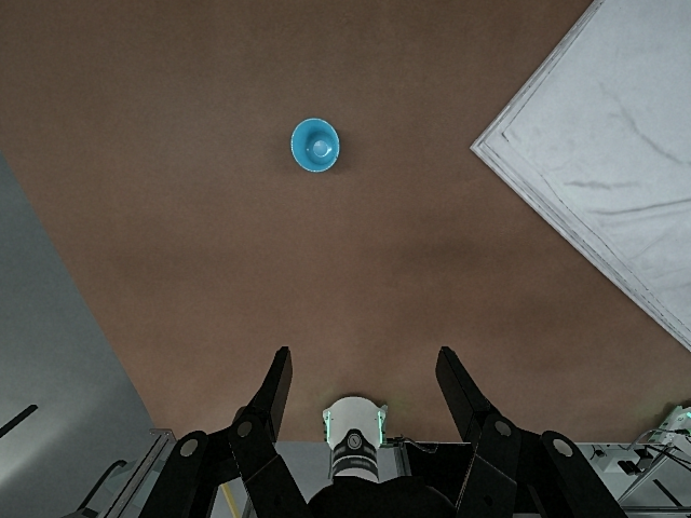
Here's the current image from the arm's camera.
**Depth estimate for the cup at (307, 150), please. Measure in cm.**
Approximately 42.6 centimetres

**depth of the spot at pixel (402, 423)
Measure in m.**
Approximately 0.746 metres

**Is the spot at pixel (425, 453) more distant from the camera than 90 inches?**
No

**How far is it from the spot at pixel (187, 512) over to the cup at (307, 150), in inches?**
Approximately 17.8 inches

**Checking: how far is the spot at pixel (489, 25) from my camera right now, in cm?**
Approximately 35.9 centimetres

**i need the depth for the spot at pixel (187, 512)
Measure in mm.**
Approximately 72 millimetres

